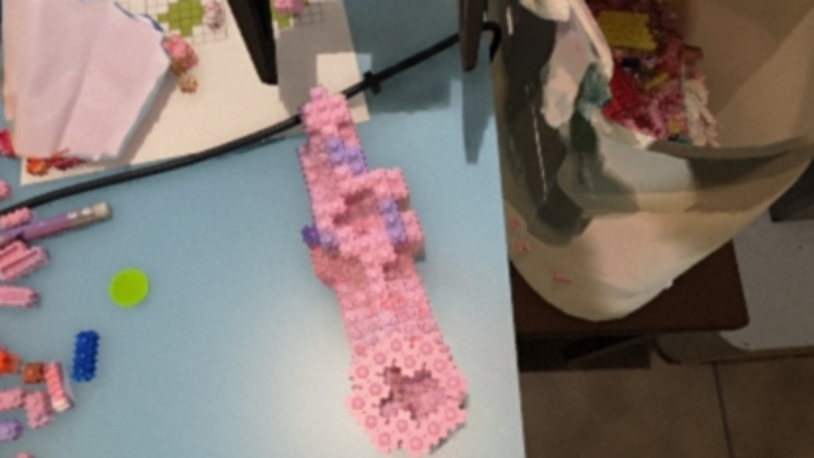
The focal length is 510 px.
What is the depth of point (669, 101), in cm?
47.0
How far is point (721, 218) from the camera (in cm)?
30.0
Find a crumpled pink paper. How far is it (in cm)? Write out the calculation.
Location: (80, 45)
Opposite edges: (0, 58), (170, 62)
Size in pixels = sqrt((170 - 0)^2 + (62 - 58)^2) = 170 px
Real size ≈ 9.2 cm
Depth = focal length * real size / size in pixels = 510 * 9.2 / 170 = 27.6 cm
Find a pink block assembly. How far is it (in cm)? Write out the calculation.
Location: (364, 402)
Opposite edges: (370, 349), (438, 437)
Size in pixels = sqrt((438 - 370)^2 + (437 - 349)^2) = 111 px
Real size ≈ 3.7 cm
Depth = focal length * real size / size in pixels = 510 * 3.7 / 111 = 17.0 cm
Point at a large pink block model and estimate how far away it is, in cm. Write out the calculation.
Location: (362, 228)
Opposite edges: (311, 248), (415, 211)
Size in pixels = sqrt((415 - 311)^2 + (248 - 211)^2) = 110 px
Real size ≈ 5.2 cm
Depth = focal length * real size / size in pixels = 510 * 5.2 / 110 = 24.1 cm
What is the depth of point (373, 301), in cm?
22.3
